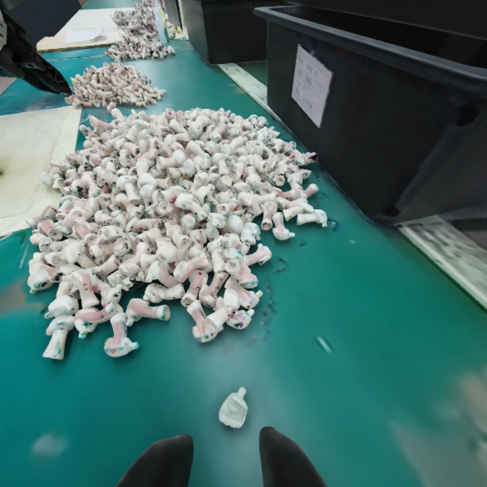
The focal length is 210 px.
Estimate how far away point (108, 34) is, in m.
0.663
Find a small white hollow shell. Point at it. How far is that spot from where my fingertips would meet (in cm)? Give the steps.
Where the fingertips would meet: at (227, 433), depth: about 7.2 cm
Small white hollow shell: at (235, 411), depth: about 9.3 cm
Forward = object depth - fingertip depth = 9.3 - 7.2 = 2.1 cm
Right of the fingertips: about 0.2 cm
Down from the fingertips: about 0.8 cm
Straight-line distance = sqrt(forward^2 + right^2 + down^2) = sqrt(2.1^2 + 0.2^2 + 0.8^2) = 2.3 cm
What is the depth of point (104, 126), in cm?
20.3
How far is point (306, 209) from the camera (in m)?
0.162
